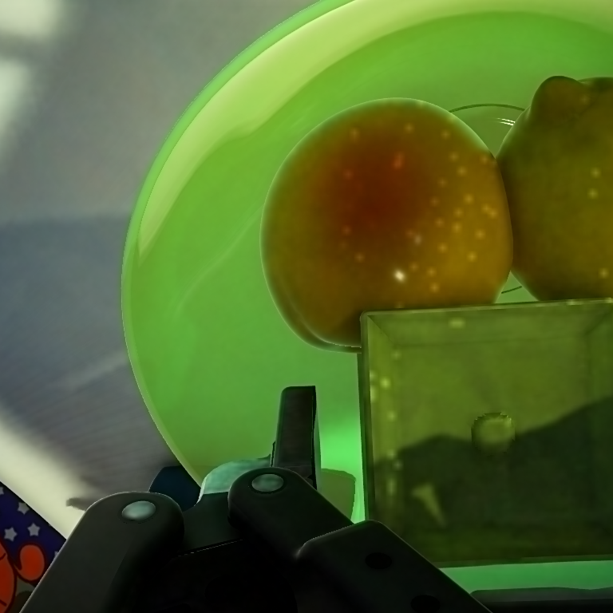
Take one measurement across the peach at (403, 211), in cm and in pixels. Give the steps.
Actual size ≈ 5.8 cm
Edges: (261, 265), (501, 175)
Size in the image = √((501 - 261)² + (265 - 175)²) = 256 px
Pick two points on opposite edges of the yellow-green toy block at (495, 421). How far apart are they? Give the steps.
Actual size ≈ 5.2 cm
Edges: (490, 304), (503, 564)
Size in the image = √((503 - 490)² + (564 - 304)²) = 260 px
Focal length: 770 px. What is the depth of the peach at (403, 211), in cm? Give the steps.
Distance from the camera = focal length × actual size / size in the image = 770 × 5.8 / 256 = 17.4 cm
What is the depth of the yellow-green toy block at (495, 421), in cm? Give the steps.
Distance from the camera = focal length × actual size / size in the image = 770 × 5.2 / 260 = 15.4 cm
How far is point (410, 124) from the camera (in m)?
0.17
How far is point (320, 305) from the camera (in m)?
0.17
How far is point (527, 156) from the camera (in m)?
0.17
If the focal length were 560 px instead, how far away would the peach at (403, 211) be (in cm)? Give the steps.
Distance from the camera = focal length × actual size / size in the image = 560 × 5.8 / 256 = 12.7 cm
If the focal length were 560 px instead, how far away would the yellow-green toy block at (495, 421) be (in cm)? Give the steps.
Distance from the camera = focal length × actual size / size in the image = 560 × 5.2 / 260 = 11.2 cm
